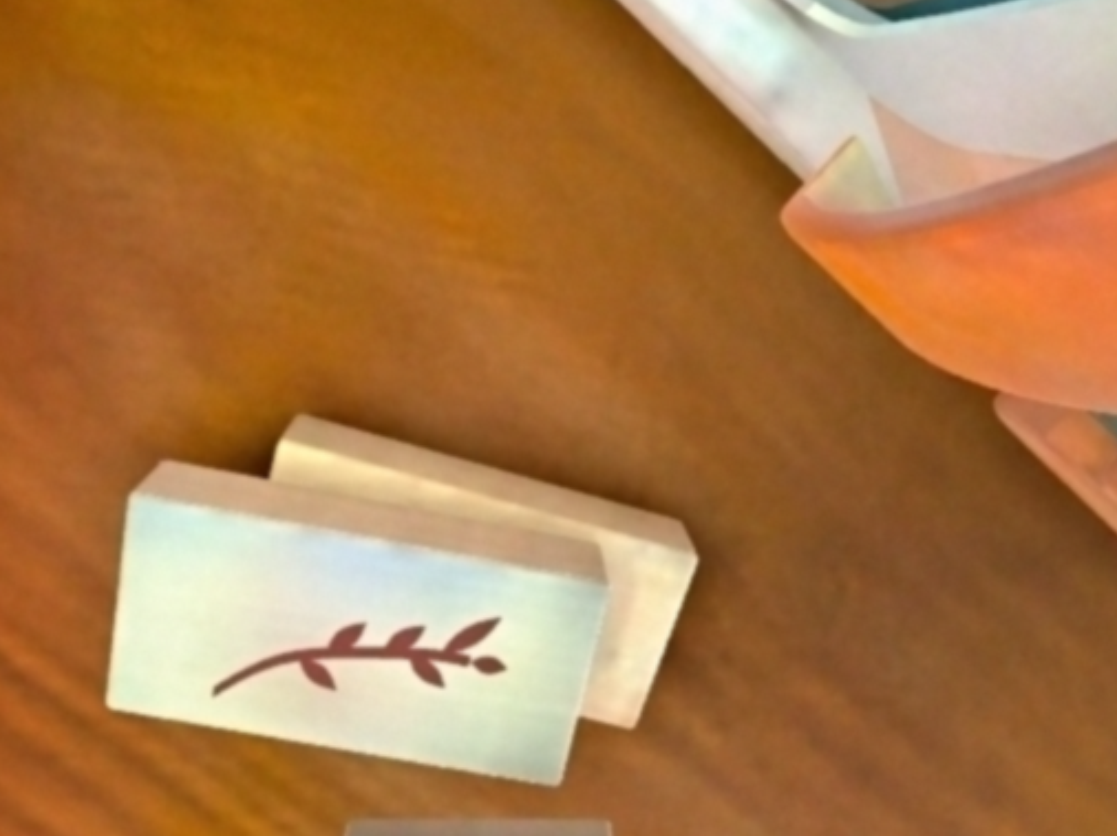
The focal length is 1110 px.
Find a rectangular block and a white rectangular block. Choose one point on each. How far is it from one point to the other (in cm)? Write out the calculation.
Rectangular block: at (654, 541), depth ≈ 15.6 cm
White rectangular block: at (204, 563), depth ≈ 14.0 cm
Gap across the image ≈ 5.9 cm
Depth gap = 15.6 - 14.0 = 1.6 cm
Total distance = sqrt(gap across the image^2 + depth gap^2) = sqrt(5.9^2 + 1.6^2) = 6.1 cm
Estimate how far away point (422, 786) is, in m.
0.18
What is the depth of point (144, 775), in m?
0.18
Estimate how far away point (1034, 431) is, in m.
0.14
